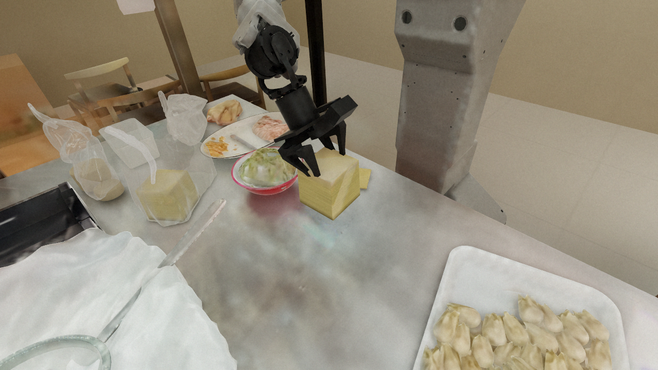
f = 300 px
1. What's the camera's distance to the spot at (162, 273)? No need to be exact.
0.35 metres
2. What's the camera's distance to the dumpling at pixel (501, 348)? No need to be exact.
0.43 metres
3. What's the camera's distance to the long handled round utensil at pixel (59, 351)? No need to be exact.
0.31 metres
4. What's the camera's distance to the spot at (22, 277)? No need to be exact.
0.34 metres
5. What's the camera's distance to the spot at (241, 33)? No need to be exact.
0.48 metres
6. What's the camera's distance to the spot at (422, 60)? No need to be exact.
0.74 metres
7. the depth at the spot at (431, 353)? No need to be exact.
0.43 metres
8. What distance is the spot at (64, 199) from the camera at? No need to be exact.
0.54 metres
